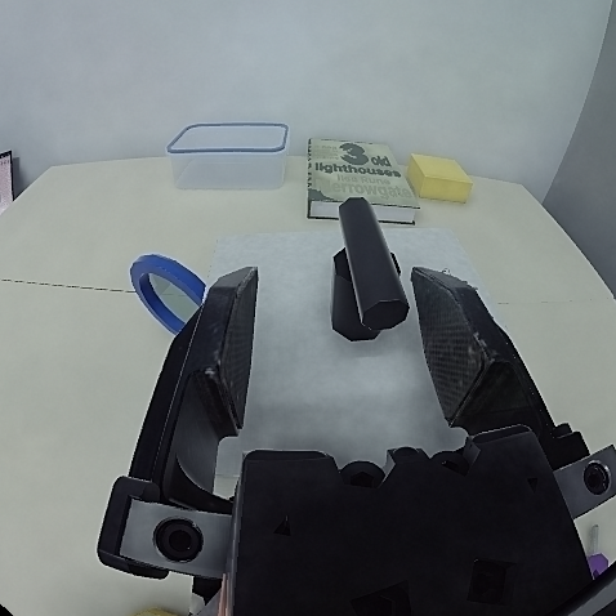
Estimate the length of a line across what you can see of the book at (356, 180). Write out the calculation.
Physical span ≈ 16.4 cm
Edges: (308, 178), (408, 184)
Span in pixels = sqrt((408 - 308)^2 + (184 - 178)^2) = 100 px
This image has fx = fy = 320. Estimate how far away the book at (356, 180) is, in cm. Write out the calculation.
Distance = focal length * physical span / span in pixels = 320 * 16.4 / 100 = 52.5 cm
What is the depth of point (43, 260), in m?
0.352
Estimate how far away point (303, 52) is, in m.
0.519
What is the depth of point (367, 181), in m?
0.498
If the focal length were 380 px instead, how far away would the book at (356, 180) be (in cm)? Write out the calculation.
Distance = focal length * physical span / span in pixels = 380 * 16.4 / 100 = 62.3 cm
